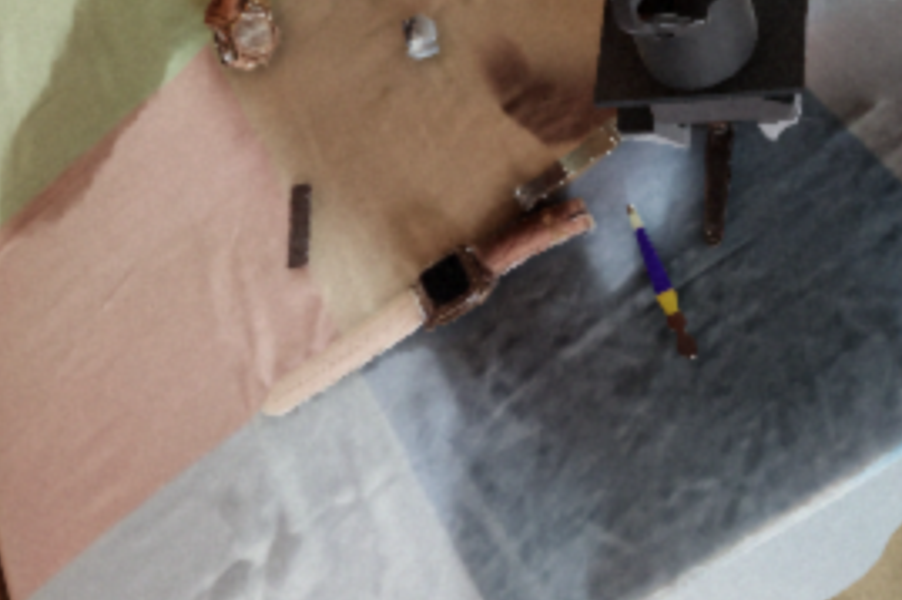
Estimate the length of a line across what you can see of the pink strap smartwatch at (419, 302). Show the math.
Actual size ≈ 24.0 cm
Edges: (268, 389), (586, 207)
Size in the image = √((586 - 268)² + (389 - 207)²) = 366 px
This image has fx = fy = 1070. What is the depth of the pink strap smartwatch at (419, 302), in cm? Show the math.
Distance from the camera = focal length × actual size / size in the image = 1070 × 24.0 / 366 = 70.2 cm
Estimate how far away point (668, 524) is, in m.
0.575
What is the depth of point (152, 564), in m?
0.704
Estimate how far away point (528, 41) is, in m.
0.732
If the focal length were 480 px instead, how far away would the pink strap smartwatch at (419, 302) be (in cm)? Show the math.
Distance from the camera = focal length × actual size / size in the image = 480 × 24.0 / 366 = 31.5 cm
